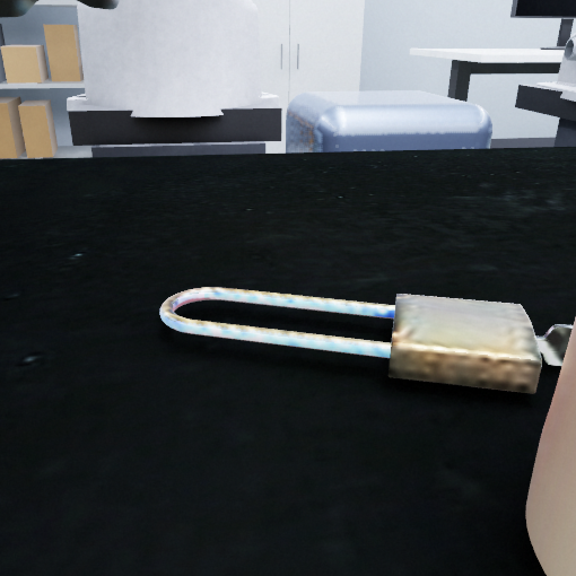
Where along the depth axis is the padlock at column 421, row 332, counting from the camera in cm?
15.3
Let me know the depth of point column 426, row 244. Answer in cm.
25.8
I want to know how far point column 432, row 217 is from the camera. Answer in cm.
29.6
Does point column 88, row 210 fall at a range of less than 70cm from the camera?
Yes
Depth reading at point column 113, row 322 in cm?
18.6
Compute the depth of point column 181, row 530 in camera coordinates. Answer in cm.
10.7
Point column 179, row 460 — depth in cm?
12.5
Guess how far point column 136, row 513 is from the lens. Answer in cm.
11.1
